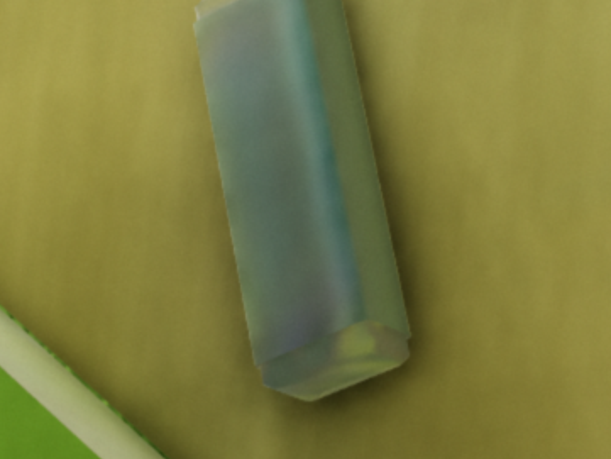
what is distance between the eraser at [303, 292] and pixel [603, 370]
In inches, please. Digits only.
1.4
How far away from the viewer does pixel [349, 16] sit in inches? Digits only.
13.3
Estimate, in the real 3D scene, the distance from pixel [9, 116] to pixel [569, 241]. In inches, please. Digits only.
3.4
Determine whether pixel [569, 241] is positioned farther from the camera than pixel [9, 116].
no
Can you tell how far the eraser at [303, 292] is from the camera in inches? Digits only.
12.6
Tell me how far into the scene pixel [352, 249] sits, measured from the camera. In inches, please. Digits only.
12.5
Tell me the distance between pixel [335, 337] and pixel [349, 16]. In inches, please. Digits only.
1.7
